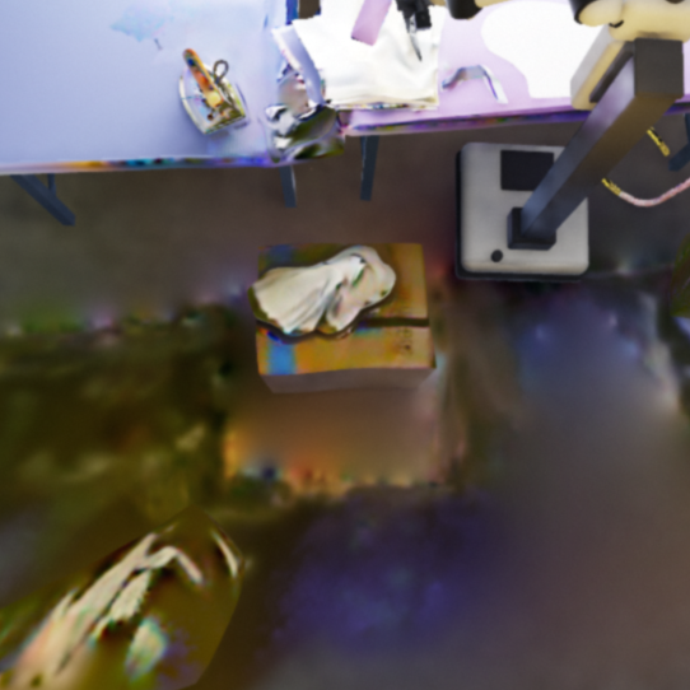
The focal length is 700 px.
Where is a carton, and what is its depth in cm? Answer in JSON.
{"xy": [388, 355], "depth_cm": 212.6}
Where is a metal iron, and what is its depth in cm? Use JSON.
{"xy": [209, 103], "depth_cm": 182.1}
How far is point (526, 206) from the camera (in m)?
2.367
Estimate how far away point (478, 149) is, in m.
2.528
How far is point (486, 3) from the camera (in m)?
1.544
